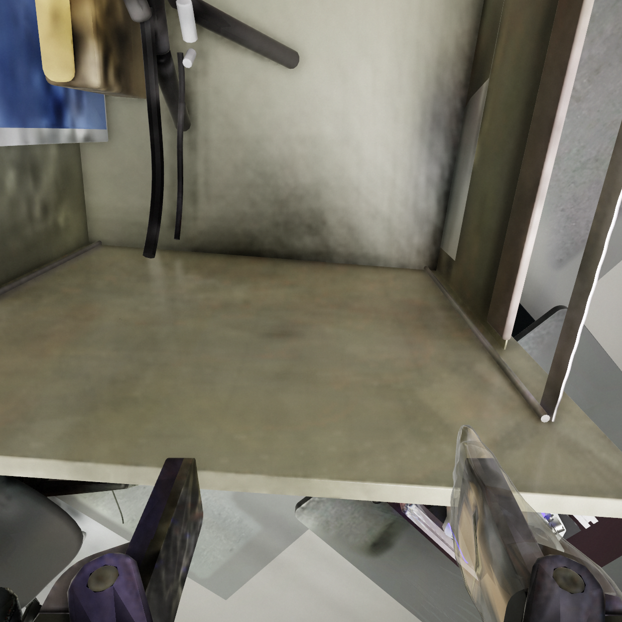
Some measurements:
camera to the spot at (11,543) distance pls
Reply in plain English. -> The depth is 1318 millimeters.
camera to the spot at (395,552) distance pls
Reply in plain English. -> The depth is 894 millimeters.
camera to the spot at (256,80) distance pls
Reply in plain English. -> The depth is 381 millimeters.
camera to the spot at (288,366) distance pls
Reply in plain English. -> The depth is 236 millimeters.
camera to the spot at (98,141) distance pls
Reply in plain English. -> The depth is 382 millimeters.
